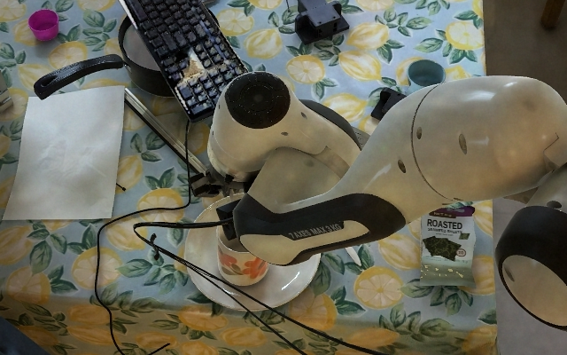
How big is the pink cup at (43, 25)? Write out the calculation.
Real size ≈ 6.3 cm
Edges: (43, 9), (43, 40)
Apparent size = 40 − 9 = 31 px
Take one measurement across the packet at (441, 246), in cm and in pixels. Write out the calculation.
Real size ≈ 8.3 cm
Edges: (421, 246), (473, 246)
Apparent size = 473 − 421 = 52 px
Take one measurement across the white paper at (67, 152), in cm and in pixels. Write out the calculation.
Real size ≈ 17.8 cm
Edges: (20, 147), (118, 159)
Apparent size = √((118 − 20)² + (159 − 147)²) = 99 px
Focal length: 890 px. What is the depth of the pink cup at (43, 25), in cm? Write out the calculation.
Depth = focal length × real size ÷ apparent size = 890 × 6.3 ÷ 31 = 180.9 cm
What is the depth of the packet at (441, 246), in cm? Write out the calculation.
Depth = focal length × real size ÷ apparent size = 890 × 8.3 ÷ 52 = 142.1 cm
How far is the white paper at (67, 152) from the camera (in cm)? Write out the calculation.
Depth = focal length × real size ÷ apparent size = 890 × 17.8 ÷ 99 = 160.0 cm
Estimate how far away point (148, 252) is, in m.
1.452
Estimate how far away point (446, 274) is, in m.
1.395
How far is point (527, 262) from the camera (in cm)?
65.5
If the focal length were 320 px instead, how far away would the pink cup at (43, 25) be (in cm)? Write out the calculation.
Depth = focal length × real size ÷ apparent size = 320 × 6.3 ÷ 31 = 65.0 cm
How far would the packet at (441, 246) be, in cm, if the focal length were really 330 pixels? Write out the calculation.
Depth = focal length × real size ÷ apparent size = 330 × 8.3 ÷ 52 = 52.7 cm
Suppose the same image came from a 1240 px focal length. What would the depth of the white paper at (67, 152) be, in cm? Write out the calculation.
Depth = focal length × real size ÷ apparent size = 1240 × 17.8 ÷ 99 = 222.9 cm
